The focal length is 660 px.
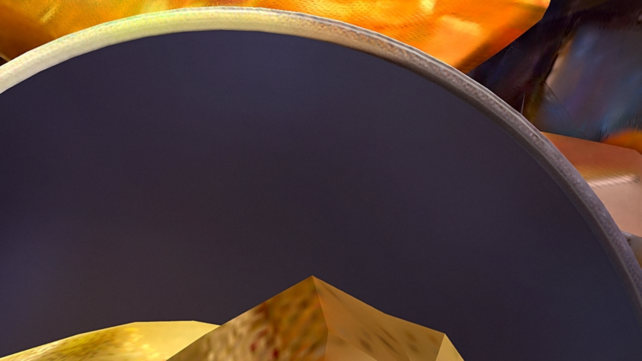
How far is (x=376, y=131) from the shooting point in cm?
21.8

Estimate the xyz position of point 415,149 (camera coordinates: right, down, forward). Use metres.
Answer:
(0.031, -0.010, 0.216)

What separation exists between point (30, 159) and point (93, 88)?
35 mm

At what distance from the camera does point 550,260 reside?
0.681 ft

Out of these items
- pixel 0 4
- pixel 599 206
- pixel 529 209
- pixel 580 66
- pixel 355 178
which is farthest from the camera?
pixel 580 66

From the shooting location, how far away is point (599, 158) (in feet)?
1.63

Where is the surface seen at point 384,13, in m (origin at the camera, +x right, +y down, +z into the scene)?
(0.030, -0.079, 0.313)

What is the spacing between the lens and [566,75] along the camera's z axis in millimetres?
536

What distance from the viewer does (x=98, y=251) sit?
0.24 metres

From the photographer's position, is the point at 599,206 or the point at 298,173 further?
the point at 298,173

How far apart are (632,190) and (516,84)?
0.13 metres

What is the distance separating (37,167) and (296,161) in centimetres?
8.8

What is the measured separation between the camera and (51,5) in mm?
379

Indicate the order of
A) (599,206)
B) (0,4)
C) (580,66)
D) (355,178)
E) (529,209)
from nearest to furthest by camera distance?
(599,206) → (529,209) → (355,178) → (0,4) → (580,66)

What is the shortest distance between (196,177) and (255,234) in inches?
1.17

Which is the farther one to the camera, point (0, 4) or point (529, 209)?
point (0, 4)

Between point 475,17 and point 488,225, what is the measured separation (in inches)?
4.74

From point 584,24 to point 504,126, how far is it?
40.5 centimetres

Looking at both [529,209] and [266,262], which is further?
[266,262]

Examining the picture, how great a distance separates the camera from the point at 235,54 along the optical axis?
7.93 inches

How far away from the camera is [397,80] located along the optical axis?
194mm

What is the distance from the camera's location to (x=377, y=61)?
19.0 cm

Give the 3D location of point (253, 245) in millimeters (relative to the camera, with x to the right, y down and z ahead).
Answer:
(-25, 24, 241)
